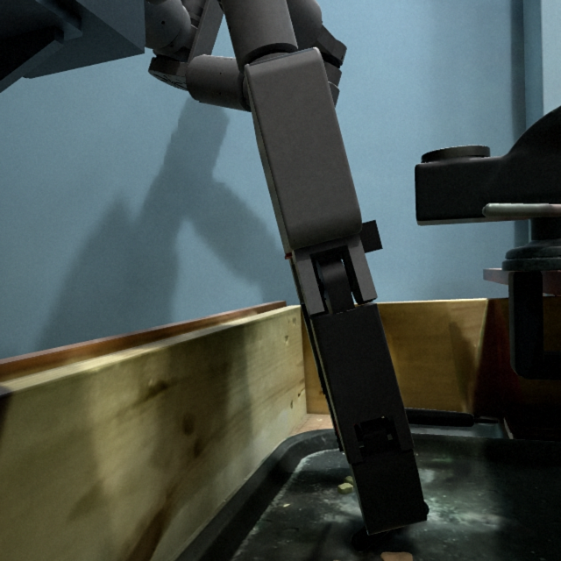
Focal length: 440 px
Q: Quick one: how much further out is the spot at (425, 401) than the spot at (349, 293)? In meters, please.
A: 0.310
Q: If I'm looking through this camera, how far away is the black bench vice located at (520, 175)? In meters, please.
A: 0.291
Q: How distant is the black bench vice located at (520, 175) from the spot at (349, 293)? In meters, please.
A: 0.140
Q: Using depth, how far is the spot at (415, 542) from the spot at (318, 331)? In meters, please.
A: 0.173
Q: I want to know how far the spot at (415, 542) is from the camera. In meters, please.
A: 0.309
Q: Along the viewing direction, how far away is the spot at (74, 481)? In meters, please.
A: 0.224
Q: Tell me the depth offset from the spot at (318, 331) to the spot at (2, 17). In meters, please.
A: 0.151
